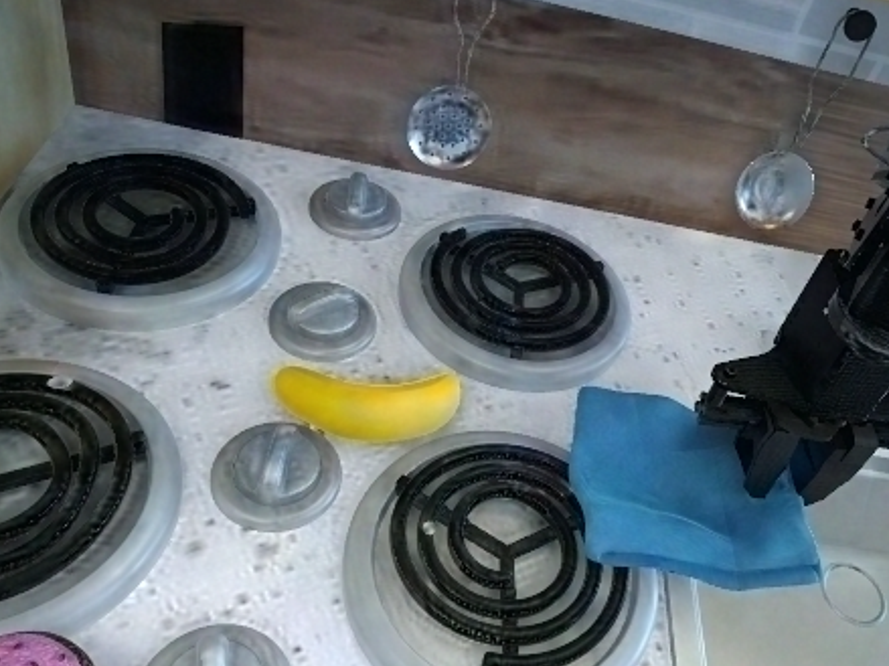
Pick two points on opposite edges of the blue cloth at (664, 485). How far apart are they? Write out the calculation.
Real span ≈ 10.3 cm
Endpoints: (569, 466), (805, 515)
Span in pixels = √((805 − 569)² + (515 − 466)²) = 241 px
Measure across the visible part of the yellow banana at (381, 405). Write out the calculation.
Real span ≈ 8.0 cm
Endpoints: (277, 400), (455, 409)
Span in pixels = √((455 − 277)² + (409 − 400)²) = 178 px
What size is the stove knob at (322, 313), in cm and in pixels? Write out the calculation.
Real span ≈ 3.4 cm
Endpoints: (288, 313), (357, 313)
Span in pixels = 357 − 288 = 69 px
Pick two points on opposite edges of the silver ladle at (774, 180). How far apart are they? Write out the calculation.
Real span ≈ 5.2 cm
Endpoints: (774, 151), (774, 230)
Span in pixels = 230 − 151 = 79 px
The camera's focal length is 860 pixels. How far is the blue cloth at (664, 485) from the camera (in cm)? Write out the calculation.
Distance = focal length × real span ÷ span in pixels = 860 × 10.3 ÷ 241 = 36.8 cm
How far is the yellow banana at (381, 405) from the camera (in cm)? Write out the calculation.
Distance = focal length × real span ÷ span in pixels = 860 × 8.0 ÷ 178 = 38.7 cm
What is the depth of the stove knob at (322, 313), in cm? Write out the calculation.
Distance = focal length × real span ÷ span in pixels = 860 × 3.4 ÷ 69 = 42.4 cm
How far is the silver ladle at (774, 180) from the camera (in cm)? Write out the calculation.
Distance = focal length × real span ÷ span in pixels = 860 × 5.2 ÷ 79 = 56.6 cm
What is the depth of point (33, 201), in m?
0.434
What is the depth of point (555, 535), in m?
0.374
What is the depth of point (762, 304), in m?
0.548
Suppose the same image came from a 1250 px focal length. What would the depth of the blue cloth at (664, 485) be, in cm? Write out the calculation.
Distance = focal length × real span ÷ span in pixels = 1250 × 10.3 ÷ 241 = 53.4 cm
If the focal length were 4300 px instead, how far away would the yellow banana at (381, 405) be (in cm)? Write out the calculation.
Distance = focal length × real span ÷ span in pixels = 4300 × 8.0 ÷ 178 = 193.3 cm
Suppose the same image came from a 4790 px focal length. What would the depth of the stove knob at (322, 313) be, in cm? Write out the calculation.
Distance = focal length × real span ÷ span in pixels = 4790 × 3.4 ÷ 69 = 236.0 cm
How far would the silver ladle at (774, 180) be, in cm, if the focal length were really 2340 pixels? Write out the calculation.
Distance = focal length × real span ÷ span in pixels = 2340 × 5.2 ÷ 79 = 154.0 cm
